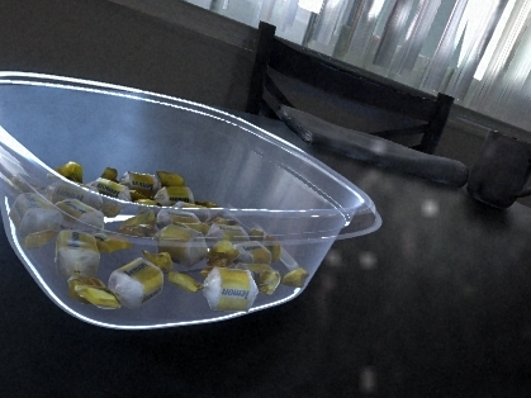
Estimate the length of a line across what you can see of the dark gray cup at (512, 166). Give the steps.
Physical size ~ 10.8 cm
Edge pixels: (496, 207), (523, 140)
Size in the image = sqrt((523 - 496)**2 + (207 - 140)**2) = 72 px
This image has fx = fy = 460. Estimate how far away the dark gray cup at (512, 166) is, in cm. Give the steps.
Distance from the camera = focal length * physical size / size in the image = 460 * 10.8 / 72 = 69.0 cm
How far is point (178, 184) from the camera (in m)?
0.281
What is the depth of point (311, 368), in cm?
18.3
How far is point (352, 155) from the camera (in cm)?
67.0
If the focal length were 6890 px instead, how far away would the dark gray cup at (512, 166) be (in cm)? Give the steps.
Distance from the camera = focal length * physical size / size in the image = 6890 * 10.8 / 72 = 1033.5 cm
